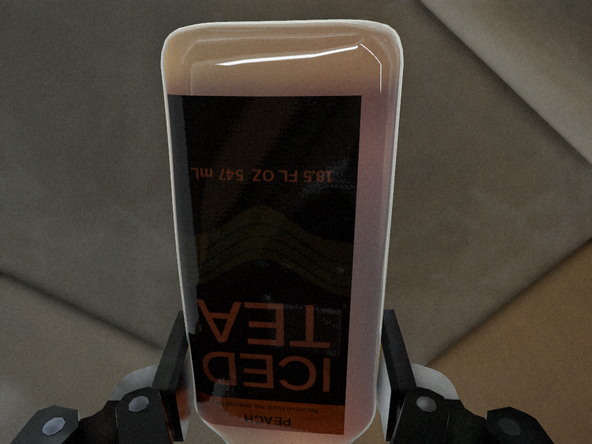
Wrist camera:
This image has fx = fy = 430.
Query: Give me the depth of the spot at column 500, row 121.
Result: Roughly 20 cm from the viewpoint.
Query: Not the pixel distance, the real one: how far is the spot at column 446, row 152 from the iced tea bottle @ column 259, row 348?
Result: Close to 13 cm.
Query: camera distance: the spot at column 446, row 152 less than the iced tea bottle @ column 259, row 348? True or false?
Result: false
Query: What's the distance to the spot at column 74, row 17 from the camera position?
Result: Approximately 18 cm.
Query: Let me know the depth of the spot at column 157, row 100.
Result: About 19 cm.
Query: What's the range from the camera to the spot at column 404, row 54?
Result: It's 18 cm away.
